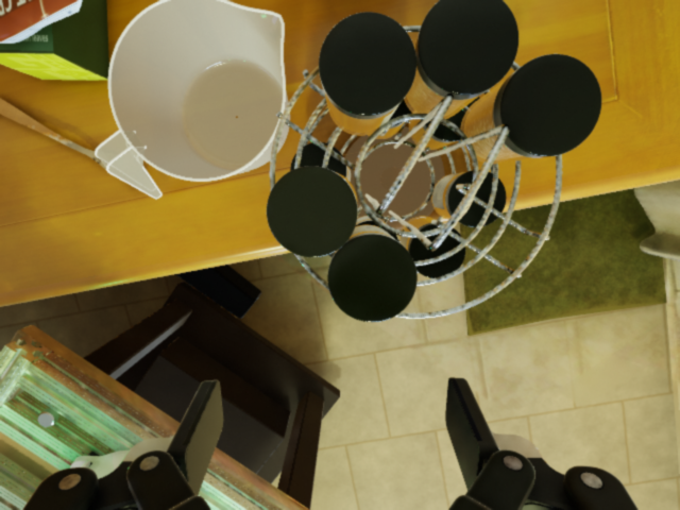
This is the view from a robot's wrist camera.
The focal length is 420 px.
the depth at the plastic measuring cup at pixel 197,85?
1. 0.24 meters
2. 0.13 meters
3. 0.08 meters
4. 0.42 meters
4. 0.42 meters

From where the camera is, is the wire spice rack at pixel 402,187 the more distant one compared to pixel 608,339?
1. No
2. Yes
1. No

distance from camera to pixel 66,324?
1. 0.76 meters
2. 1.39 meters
2. 1.39 meters

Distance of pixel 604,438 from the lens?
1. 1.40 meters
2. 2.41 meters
1. 1.40 meters

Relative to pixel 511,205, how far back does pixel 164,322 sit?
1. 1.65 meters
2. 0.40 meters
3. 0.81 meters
3. 0.81 meters

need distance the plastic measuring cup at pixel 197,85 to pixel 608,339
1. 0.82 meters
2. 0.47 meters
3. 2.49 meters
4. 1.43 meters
4. 1.43 meters

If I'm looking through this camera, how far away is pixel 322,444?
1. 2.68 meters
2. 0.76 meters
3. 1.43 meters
3. 1.43 meters

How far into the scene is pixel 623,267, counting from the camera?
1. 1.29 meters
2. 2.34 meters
1. 1.29 meters

